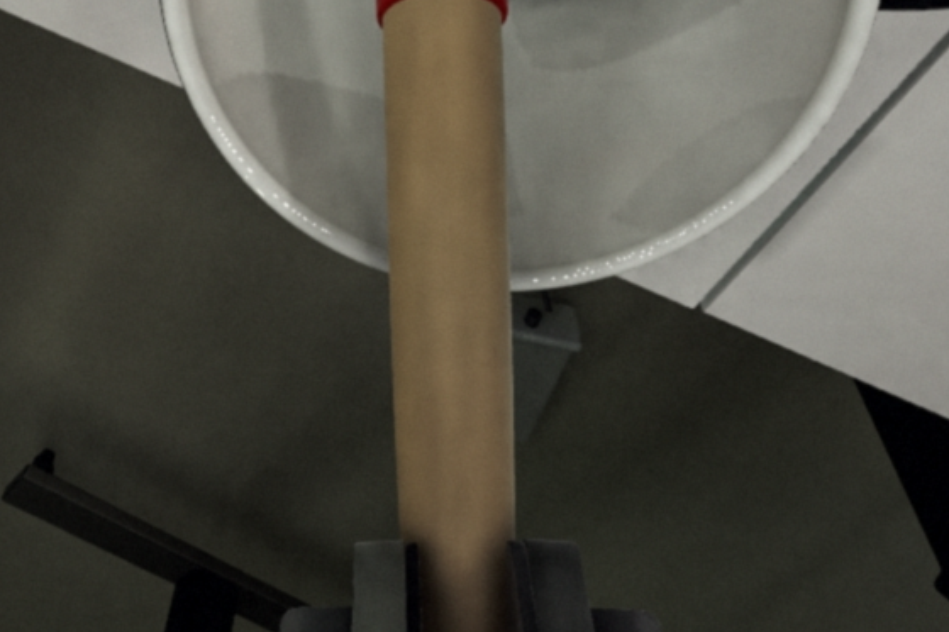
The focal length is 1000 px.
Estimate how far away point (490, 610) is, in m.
0.098
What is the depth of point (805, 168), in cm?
23.9
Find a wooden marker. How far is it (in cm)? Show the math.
Location: (465, 280)
Endpoints: (391, 337), (511, 333)
Size in pixels = √((511 - 391)² + (337 - 333)²) = 120 px
Actual size ≈ 1.3 cm
Depth = focal length · actual size / size in pixels = 1000 · 1.3 / 120 = 10.8 cm
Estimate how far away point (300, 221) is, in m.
0.132
